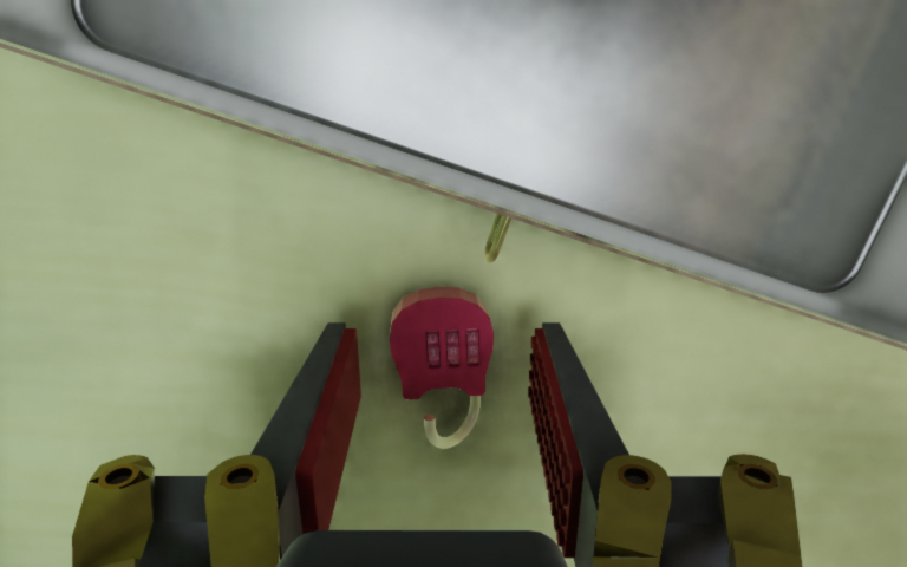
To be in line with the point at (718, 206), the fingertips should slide eight centimetres right.
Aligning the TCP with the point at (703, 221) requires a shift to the right.
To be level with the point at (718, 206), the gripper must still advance four centimetres.
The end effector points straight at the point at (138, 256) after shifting nine centimetres left and two centimetres up.
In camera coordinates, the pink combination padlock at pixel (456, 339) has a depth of eighteen centimetres.
